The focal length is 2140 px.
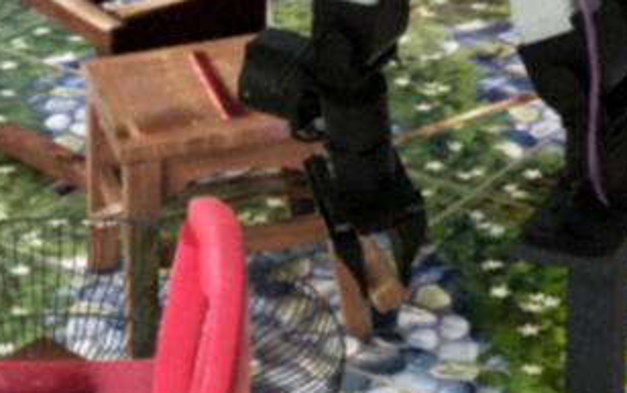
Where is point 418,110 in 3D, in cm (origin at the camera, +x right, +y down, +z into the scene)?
(13.3, -10.9, 272.7)

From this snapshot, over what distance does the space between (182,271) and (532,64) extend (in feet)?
1.819

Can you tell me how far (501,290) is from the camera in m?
2.318

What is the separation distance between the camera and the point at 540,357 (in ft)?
7.198

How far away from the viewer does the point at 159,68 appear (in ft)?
7.377

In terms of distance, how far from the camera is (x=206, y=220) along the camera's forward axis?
1132mm

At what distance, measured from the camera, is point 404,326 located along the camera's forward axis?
7.405 feet

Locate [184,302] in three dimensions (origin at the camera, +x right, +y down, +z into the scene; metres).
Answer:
(-0.072, 0.059, 1.202)

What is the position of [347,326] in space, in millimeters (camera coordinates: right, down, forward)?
(35, 136, 2236)

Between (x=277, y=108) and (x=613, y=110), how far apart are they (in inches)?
11.77

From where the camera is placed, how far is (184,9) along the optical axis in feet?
8.050

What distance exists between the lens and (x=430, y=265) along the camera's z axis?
2371 millimetres

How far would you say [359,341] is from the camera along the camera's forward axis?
223.5cm

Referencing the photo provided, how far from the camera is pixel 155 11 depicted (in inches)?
95.84
